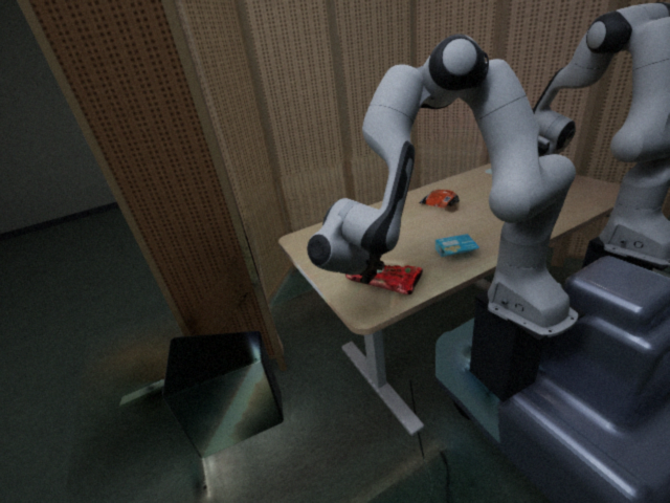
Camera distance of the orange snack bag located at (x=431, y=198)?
1.53 m

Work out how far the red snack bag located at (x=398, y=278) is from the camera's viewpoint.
1.08 m

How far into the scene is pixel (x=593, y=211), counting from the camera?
1.33 m

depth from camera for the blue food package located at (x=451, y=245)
1.18 m

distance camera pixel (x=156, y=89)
1.13 m

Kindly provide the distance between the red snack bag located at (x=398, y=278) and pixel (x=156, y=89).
0.99 m

